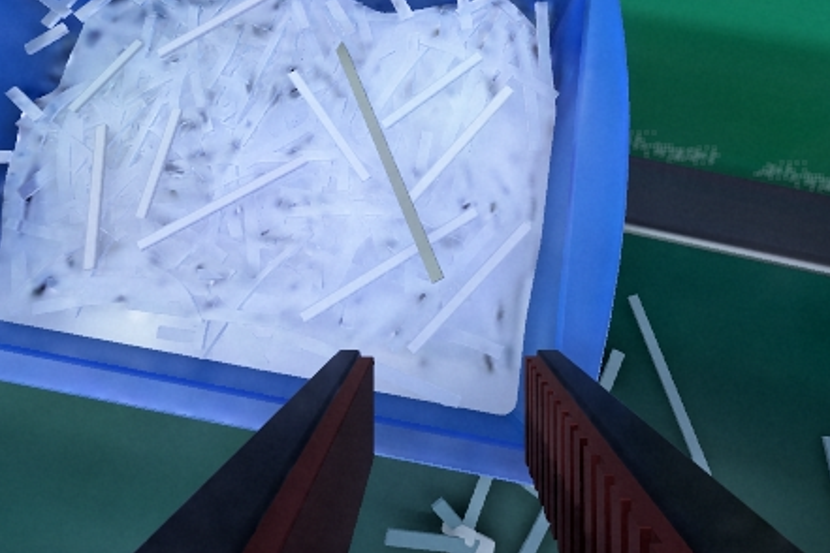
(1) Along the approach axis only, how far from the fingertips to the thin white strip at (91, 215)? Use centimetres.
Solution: I'd say 7.0 cm.
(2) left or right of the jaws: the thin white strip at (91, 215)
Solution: Going by the photo, left.
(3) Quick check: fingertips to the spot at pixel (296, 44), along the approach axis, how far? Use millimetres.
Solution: 98 mm.
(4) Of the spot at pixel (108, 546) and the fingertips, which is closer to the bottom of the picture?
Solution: The spot at pixel (108, 546) is closer to the bottom edge than the fingertips.
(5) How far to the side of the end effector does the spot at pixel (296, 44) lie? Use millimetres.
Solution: From here, 63 mm left.
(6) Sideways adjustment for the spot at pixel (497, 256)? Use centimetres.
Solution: Something like 1.8 cm right.
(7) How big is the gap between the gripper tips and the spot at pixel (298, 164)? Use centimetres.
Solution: The gap is 11.6 cm.
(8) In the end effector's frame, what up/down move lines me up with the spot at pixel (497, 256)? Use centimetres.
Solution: Move the gripper 2.7 cm up.
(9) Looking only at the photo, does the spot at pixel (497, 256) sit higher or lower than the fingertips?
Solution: The spot at pixel (497, 256) is higher in the photo.
